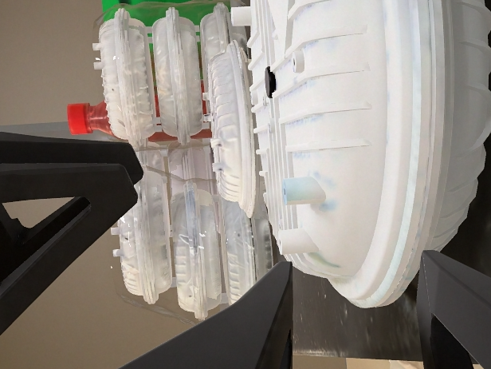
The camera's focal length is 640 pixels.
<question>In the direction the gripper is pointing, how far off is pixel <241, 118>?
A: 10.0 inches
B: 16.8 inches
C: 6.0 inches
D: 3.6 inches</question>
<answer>B: 16.8 inches</answer>
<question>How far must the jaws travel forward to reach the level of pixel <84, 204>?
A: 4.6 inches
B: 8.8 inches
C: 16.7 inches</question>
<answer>A: 4.6 inches</answer>
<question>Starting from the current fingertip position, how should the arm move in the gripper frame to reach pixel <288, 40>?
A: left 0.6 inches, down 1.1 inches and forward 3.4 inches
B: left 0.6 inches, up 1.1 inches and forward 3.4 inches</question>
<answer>B: left 0.6 inches, up 1.1 inches and forward 3.4 inches</answer>
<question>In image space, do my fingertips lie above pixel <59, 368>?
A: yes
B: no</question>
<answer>A: yes</answer>
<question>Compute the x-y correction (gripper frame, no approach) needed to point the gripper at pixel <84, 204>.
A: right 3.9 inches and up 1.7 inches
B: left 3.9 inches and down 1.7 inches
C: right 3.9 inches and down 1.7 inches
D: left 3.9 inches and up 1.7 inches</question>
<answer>B: left 3.9 inches and down 1.7 inches</answer>
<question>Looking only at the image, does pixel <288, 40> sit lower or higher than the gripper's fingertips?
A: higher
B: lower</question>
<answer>A: higher</answer>
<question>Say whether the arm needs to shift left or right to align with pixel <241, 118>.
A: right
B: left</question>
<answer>B: left</answer>
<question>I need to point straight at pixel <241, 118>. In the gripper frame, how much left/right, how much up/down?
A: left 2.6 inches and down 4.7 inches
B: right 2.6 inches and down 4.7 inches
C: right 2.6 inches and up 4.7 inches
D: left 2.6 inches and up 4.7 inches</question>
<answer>A: left 2.6 inches and down 4.7 inches</answer>
